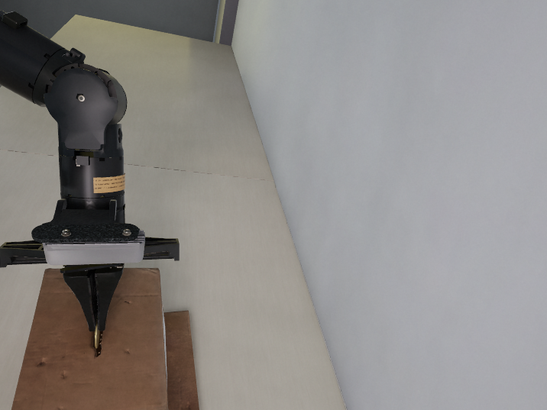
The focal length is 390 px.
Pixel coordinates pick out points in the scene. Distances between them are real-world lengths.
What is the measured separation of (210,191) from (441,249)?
1.923 feet

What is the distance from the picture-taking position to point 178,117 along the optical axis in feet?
3.763

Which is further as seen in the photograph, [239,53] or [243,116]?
[239,53]

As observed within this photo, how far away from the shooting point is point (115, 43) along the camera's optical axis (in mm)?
1551

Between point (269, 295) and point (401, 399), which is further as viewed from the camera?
point (269, 295)

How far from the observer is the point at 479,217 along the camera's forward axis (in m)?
0.344

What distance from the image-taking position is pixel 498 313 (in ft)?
1.035

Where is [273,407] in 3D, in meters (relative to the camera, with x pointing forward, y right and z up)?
(0.511, -0.001, -0.265)

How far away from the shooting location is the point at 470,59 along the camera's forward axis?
1.219 feet

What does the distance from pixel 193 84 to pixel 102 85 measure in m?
1.112

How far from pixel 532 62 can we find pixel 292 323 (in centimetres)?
47.3

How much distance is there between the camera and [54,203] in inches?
28.67

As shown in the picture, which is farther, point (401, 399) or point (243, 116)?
point (243, 116)

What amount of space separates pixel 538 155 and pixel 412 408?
0.275 meters

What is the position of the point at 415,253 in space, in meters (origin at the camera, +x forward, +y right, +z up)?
(0.424, 0.152, -0.052)

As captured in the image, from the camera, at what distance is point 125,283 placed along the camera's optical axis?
48.5 cm

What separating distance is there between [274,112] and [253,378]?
2.276 feet

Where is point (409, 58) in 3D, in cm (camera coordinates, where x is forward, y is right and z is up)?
(46.7, 16.0, 17.2)

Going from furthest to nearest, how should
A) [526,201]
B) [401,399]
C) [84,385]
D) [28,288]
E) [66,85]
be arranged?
[28,288], [401,399], [84,385], [66,85], [526,201]

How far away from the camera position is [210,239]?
2.459 feet

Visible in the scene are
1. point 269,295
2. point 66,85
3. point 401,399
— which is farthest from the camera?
point 269,295

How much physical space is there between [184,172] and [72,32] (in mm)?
1039

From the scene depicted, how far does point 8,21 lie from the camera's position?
324mm
